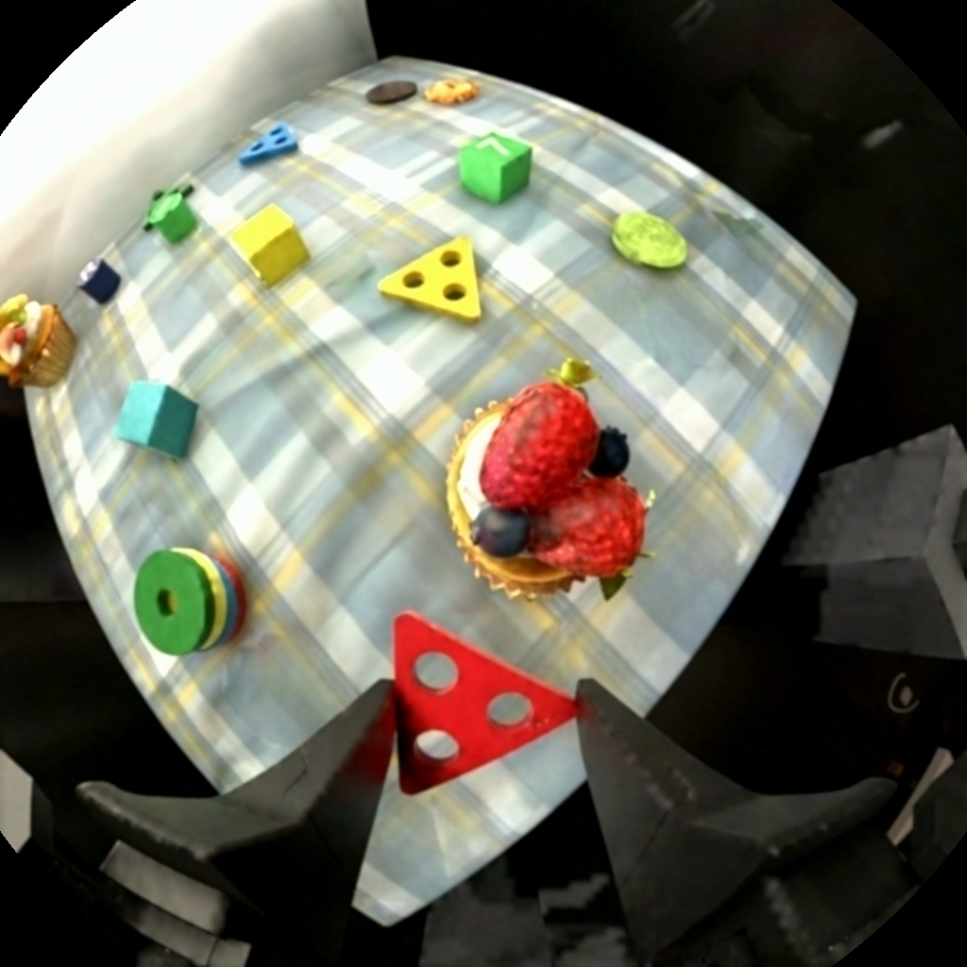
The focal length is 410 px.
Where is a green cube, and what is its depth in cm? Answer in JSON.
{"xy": [491, 173], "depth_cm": 17.8}
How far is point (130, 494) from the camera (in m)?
0.17
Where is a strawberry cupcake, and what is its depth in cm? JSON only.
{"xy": [545, 450], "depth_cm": 9.2}
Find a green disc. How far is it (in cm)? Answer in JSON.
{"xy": [156, 621], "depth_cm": 12.3}
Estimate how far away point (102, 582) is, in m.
0.16
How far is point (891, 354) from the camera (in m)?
0.43
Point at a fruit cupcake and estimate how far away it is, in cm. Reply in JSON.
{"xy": [40, 352], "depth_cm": 15.1}
